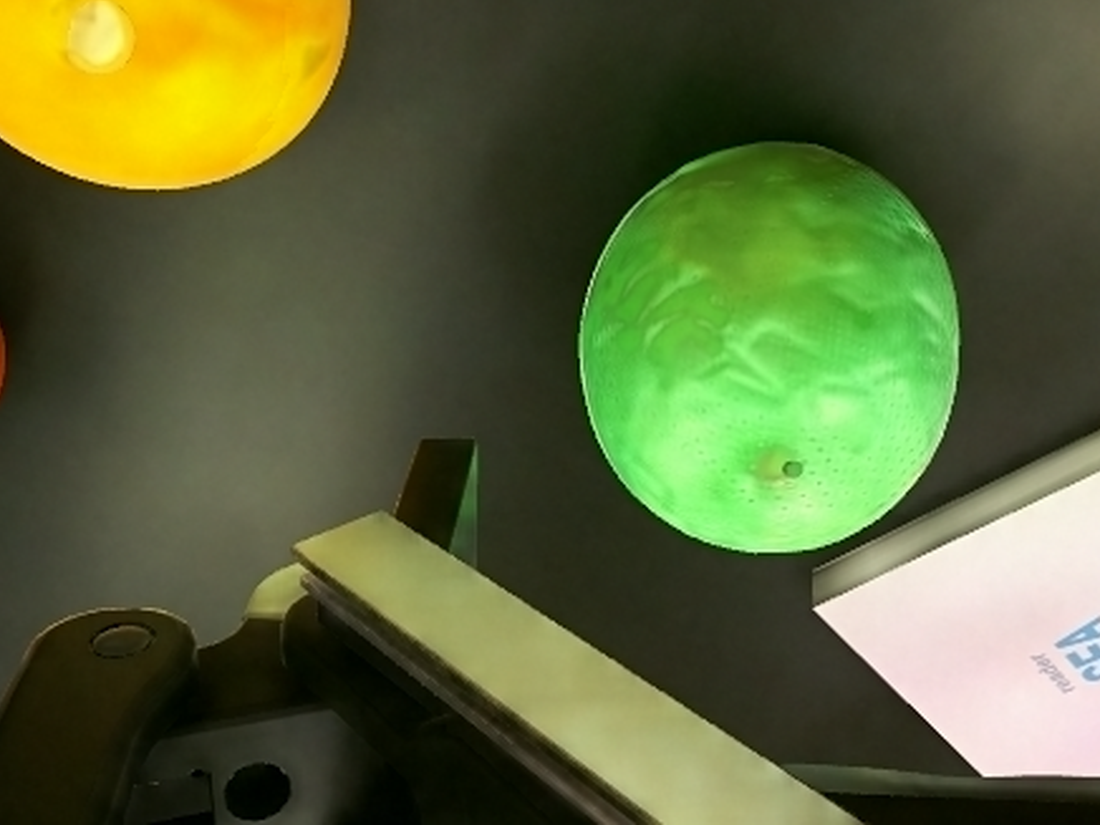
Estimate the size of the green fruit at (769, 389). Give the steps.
Physical size ≈ 7.8 cm
Opposite edges: (769, 141), (769, 551)
Apparent size = 551 - 141 = 410 px
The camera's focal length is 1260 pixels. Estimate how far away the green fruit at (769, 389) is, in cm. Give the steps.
Depth = focal length * physical size / apparent size = 1260 * 7.8 / 410 = 24.0 cm
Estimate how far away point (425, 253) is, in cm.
29.1
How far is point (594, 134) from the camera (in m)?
0.27
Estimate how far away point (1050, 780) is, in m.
0.10
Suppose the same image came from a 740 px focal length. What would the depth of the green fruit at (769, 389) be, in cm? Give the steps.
Depth = focal length * physical size / apparent size = 740 * 7.8 / 410 = 14.1 cm
